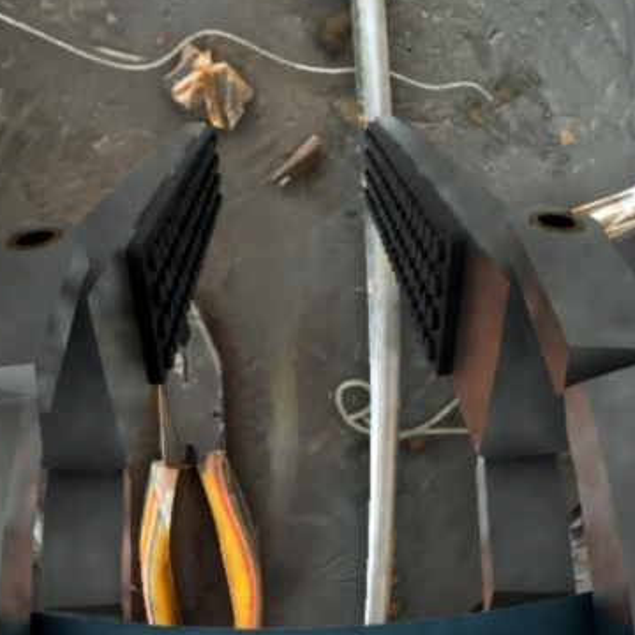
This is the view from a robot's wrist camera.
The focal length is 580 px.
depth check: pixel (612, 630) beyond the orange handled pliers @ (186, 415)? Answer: no
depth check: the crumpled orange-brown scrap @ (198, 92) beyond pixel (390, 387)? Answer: no
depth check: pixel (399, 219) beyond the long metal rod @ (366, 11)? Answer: no
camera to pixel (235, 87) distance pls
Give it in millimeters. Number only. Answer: 215
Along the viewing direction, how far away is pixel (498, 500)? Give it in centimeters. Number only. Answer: 5.8
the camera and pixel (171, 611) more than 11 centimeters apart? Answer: yes
